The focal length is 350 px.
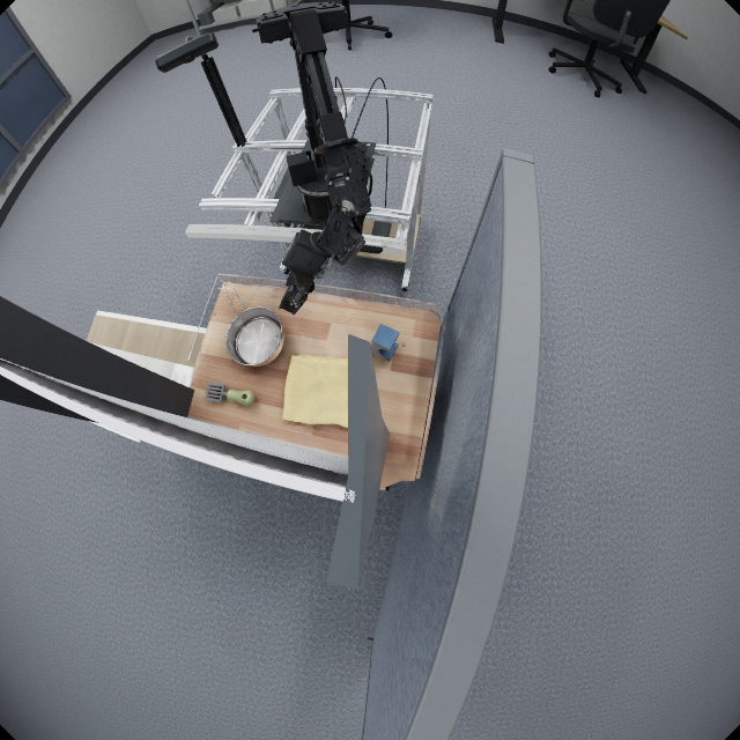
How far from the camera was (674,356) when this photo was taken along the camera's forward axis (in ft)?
3.663

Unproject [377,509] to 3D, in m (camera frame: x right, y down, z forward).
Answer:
(0.024, 0.438, 1.052)

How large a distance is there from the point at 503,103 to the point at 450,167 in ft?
2.475

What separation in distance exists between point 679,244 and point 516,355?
1873mm

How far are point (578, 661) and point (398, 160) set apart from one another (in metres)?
2.233

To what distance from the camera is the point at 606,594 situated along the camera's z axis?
90.8 cm

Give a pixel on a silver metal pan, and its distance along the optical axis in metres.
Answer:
(254, 341), 0.567 metres

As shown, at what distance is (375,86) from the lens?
1598mm

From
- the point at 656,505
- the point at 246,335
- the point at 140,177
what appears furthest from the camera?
the point at 140,177

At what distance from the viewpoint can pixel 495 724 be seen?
2.600 ft

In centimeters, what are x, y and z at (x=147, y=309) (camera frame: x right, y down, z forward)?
(-94.6, -25.8, 128.2)

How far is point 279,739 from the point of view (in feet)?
2.645

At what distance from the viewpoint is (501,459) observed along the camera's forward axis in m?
0.278

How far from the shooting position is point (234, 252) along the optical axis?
132.1cm

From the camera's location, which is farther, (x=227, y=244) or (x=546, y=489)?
(x=227, y=244)

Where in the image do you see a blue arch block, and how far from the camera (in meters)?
(389,338), 0.493 meters

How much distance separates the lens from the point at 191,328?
0.712 metres

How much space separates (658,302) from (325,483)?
1.711 m

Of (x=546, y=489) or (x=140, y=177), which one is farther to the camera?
(x=140, y=177)
